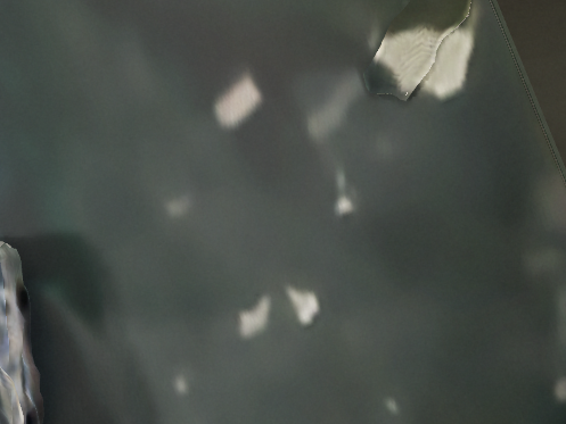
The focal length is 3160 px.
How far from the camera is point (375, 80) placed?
1999mm

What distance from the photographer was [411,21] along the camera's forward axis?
199.5 cm

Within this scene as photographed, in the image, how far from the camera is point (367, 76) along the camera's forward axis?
2.000m

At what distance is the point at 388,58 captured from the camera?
199.8 cm

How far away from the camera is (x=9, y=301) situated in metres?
1.987

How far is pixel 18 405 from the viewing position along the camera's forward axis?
1.964 m

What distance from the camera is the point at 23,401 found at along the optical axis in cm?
198.7
